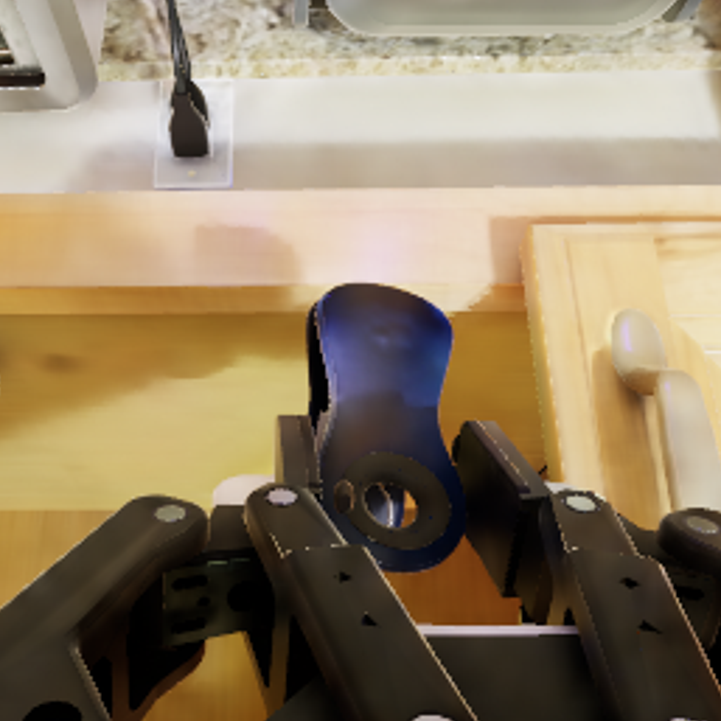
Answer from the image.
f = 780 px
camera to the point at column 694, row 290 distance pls Approximately 261 mm.
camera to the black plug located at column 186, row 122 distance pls Approximately 644 mm.
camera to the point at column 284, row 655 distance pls Approximately 102 mm.
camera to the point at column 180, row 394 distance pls Approximately 366 mm.
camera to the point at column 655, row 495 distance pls Approximately 229 mm.
